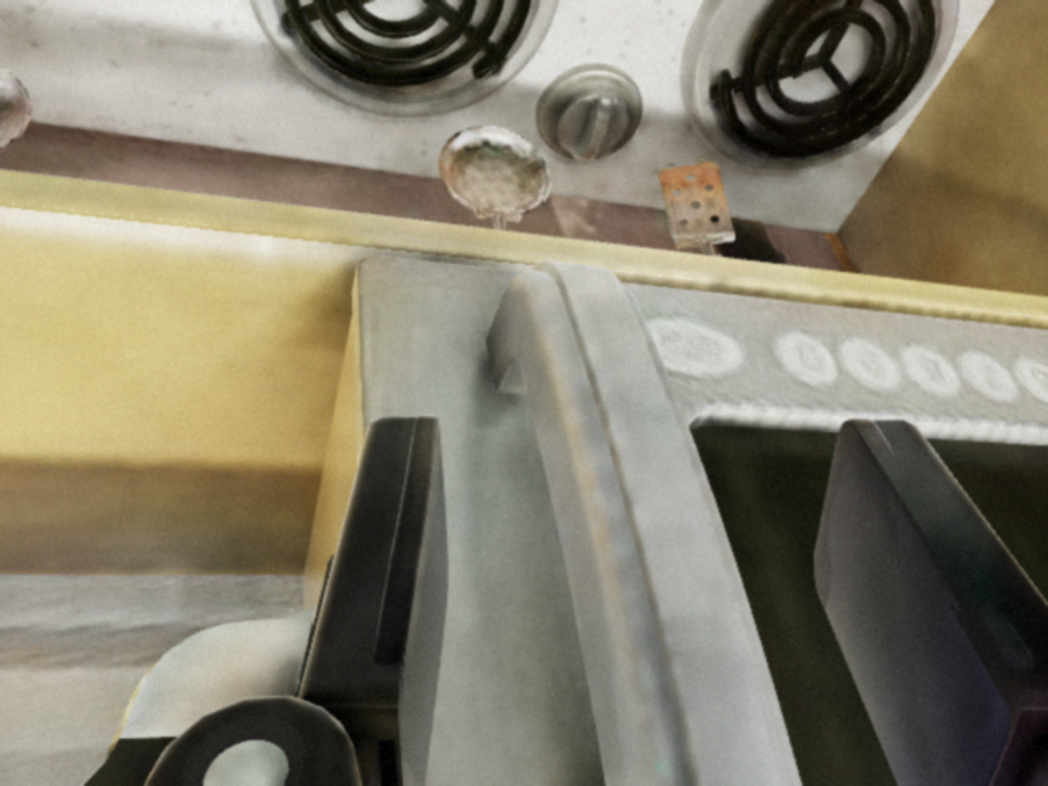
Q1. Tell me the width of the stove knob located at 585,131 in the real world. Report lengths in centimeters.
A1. 3.7 cm.

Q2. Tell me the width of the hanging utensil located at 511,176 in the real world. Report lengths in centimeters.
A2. 4.6 cm.

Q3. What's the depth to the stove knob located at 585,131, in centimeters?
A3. 43.7 cm.

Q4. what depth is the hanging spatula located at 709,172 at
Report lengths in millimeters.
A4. 410 mm.

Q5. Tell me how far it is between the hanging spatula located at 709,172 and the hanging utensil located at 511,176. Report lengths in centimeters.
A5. 9.5 cm.

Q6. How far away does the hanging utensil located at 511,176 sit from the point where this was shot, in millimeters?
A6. 381 mm.

